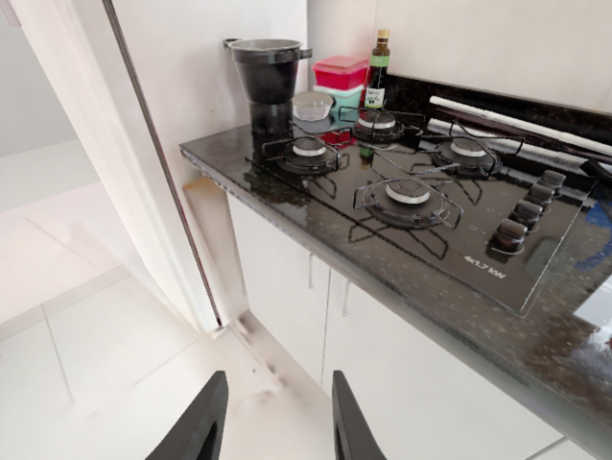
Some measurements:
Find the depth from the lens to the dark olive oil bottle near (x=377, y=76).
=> 32.8 inches
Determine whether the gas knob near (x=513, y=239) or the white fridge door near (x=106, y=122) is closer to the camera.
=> The gas knob
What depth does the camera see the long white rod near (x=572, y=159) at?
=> 24.8 inches
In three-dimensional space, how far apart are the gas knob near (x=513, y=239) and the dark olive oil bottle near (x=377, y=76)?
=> 24.5 inches
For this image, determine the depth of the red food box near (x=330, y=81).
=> 34.1 inches
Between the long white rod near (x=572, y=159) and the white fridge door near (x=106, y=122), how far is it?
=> 40.9 inches
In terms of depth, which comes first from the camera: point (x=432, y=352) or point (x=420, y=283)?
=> Point (x=420, y=283)
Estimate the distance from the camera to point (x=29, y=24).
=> 29.3 inches
